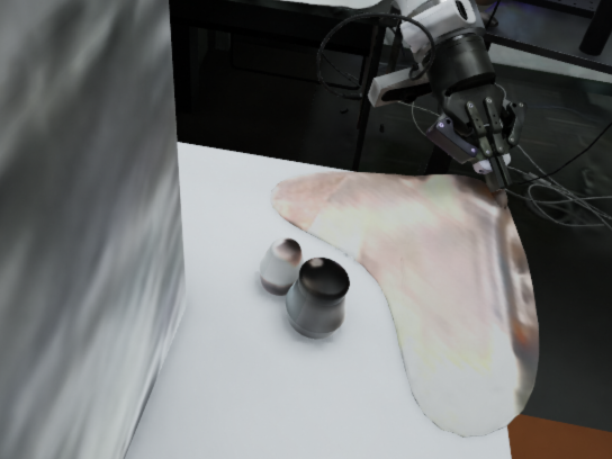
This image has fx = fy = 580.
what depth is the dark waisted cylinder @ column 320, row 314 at Depth: 52.0 cm.
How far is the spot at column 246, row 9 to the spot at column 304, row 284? Close to 79.1 cm.
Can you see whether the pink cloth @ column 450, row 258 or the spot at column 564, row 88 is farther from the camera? The spot at column 564, row 88.
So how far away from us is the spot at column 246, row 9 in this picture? The spot at column 246, row 9 sits about 112.7 cm away.
